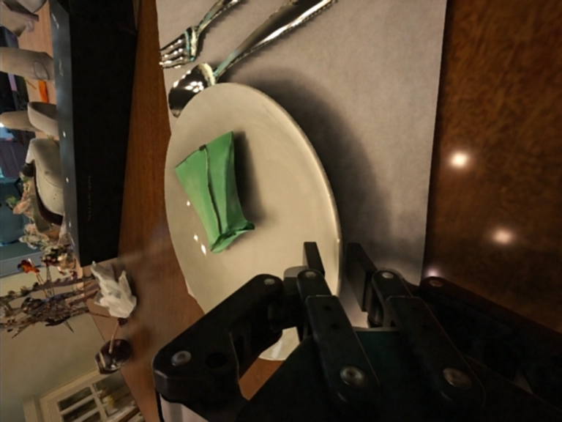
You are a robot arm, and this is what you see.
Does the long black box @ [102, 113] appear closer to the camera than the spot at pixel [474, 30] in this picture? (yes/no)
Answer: No.
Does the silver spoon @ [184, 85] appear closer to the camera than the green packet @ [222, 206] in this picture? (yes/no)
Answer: No.
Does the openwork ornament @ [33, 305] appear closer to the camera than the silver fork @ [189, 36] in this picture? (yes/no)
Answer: No.
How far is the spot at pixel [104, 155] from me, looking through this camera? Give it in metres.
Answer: 0.424
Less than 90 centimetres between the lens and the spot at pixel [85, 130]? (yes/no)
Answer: Yes.
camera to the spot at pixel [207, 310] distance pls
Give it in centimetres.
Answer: 28.8
